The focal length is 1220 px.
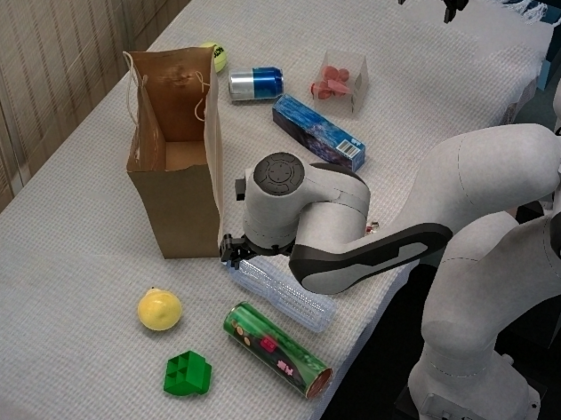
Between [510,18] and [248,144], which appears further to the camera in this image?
[510,18]

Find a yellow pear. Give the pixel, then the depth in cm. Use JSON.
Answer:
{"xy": [162, 305], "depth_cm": 212.2}

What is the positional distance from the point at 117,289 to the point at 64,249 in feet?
0.45

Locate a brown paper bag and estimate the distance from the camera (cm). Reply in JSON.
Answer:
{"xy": [164, 144], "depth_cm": 240.5}

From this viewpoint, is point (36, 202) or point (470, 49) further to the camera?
point (470, 49)

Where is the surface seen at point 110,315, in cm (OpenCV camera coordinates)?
(-30.5, 19.0, 219.3)

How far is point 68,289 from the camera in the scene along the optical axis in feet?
7.30

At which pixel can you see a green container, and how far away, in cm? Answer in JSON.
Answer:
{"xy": [186, 375], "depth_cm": 205.6}

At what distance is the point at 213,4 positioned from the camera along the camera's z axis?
104.79 inches

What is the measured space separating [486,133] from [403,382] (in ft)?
4.26

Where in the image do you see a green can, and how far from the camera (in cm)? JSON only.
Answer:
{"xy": [300, 361], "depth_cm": 206.1}

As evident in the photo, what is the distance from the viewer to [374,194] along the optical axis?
7.708 feet

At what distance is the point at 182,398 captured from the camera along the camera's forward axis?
2093 millimetres

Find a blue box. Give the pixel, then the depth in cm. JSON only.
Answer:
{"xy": [349, 151], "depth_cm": 235.0}

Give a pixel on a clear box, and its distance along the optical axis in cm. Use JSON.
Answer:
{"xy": [335, 70], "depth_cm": 243.5}

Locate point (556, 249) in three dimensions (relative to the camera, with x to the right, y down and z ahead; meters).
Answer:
(0.340, 0.049, 1.506)

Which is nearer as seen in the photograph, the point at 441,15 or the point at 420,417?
the point at 420,417

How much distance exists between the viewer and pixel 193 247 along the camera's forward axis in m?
2.23

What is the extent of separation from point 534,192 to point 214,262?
87.4cm

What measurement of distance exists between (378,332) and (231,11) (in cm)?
81.0

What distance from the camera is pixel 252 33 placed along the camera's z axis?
2.61 m

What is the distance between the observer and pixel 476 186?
1535mm

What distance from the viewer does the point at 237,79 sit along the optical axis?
96.36 inches
